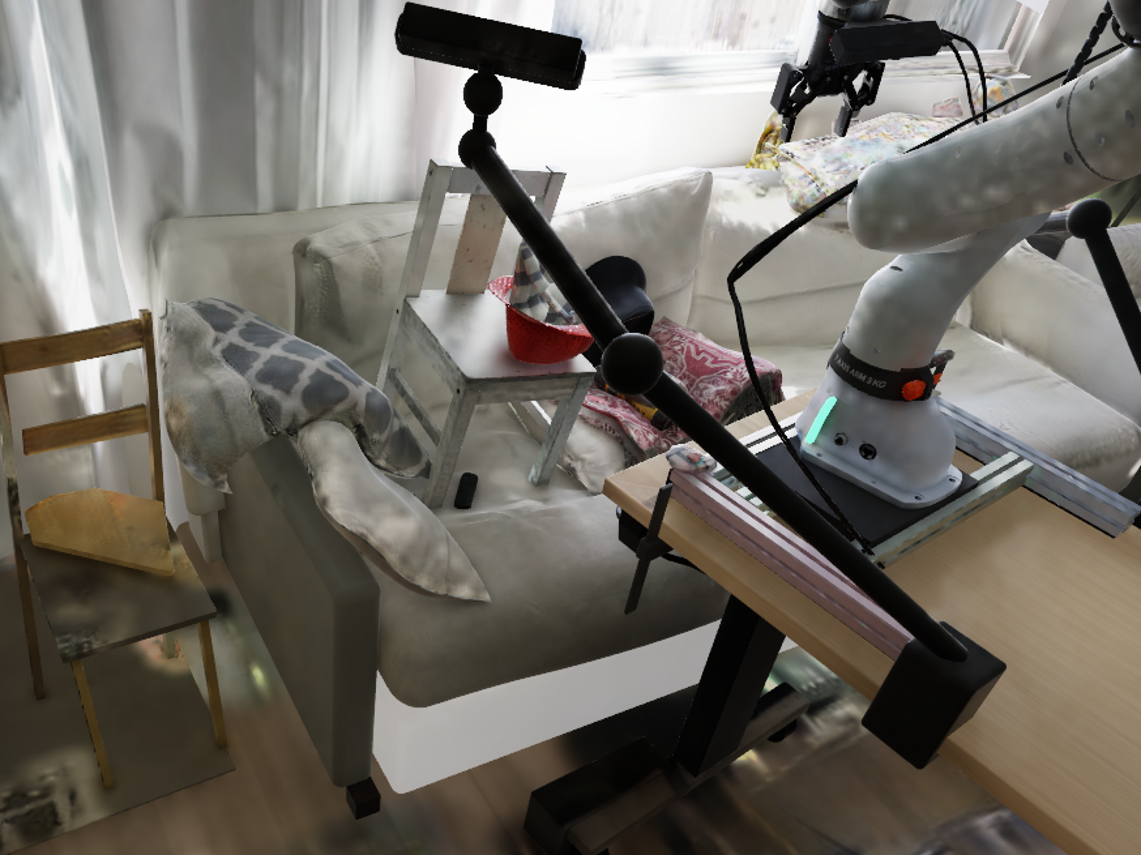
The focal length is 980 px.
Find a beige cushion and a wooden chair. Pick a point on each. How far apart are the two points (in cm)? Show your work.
Beige cushion: pixel (375, 518), depth ≈ 141.9 cm
Wooden chair: pixel (97, 584), depth ≈ 172.3 cm
Offset across the image ≈ 52.1 cm
Depth offset = 172.3 - 141.9 = 30.4 cm
Distance = √(offset across the image² + depth offset²) = √(52.1² + 30.4²) = 60.3 cm
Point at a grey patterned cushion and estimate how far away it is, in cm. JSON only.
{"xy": [252, 383], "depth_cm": 155.0}
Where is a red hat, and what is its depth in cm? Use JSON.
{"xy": [546, 347], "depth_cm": 164.3}
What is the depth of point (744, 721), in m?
1.803
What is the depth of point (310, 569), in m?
1.577
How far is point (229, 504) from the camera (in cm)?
201.6
